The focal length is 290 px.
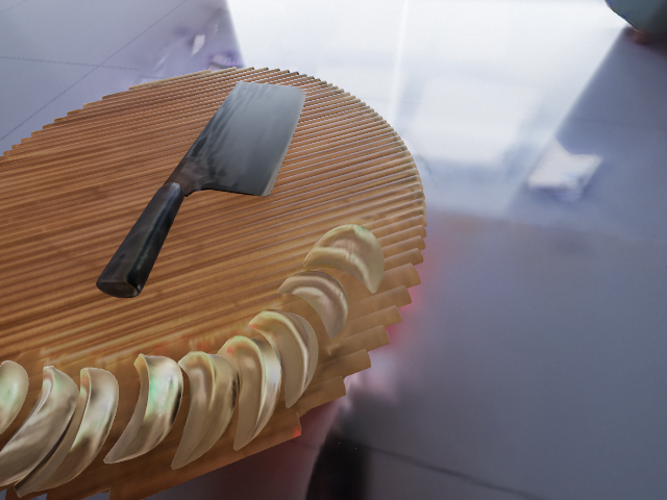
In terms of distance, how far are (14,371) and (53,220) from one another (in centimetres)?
14.2

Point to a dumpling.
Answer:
(70, 458)

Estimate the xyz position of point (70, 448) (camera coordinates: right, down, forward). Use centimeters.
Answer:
(-13.2, 10.0, 14.5)

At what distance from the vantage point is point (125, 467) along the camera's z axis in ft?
0.536

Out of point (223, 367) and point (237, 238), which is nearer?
point (223, 367)

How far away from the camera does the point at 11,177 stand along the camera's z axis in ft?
0.970

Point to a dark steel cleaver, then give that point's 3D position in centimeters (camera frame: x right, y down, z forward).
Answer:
(237,167), at (-9.3, -8.0, 27.9)

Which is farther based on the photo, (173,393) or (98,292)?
(98,292)

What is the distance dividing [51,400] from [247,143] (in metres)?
0.249

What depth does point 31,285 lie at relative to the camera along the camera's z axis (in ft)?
0.748

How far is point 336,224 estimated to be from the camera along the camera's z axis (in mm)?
247

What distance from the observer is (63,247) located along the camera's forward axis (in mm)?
246

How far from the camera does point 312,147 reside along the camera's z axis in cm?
30.2

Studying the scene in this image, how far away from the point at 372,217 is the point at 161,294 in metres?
0.179

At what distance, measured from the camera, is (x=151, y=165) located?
11.68 inches

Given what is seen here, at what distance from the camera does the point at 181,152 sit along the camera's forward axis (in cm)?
30.6

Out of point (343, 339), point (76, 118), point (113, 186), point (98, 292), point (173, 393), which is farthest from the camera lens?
point (76, 118)

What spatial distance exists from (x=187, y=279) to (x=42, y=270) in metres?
0.123

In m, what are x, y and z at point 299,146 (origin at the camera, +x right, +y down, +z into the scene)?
(-0.036, -0.109, 0.304)
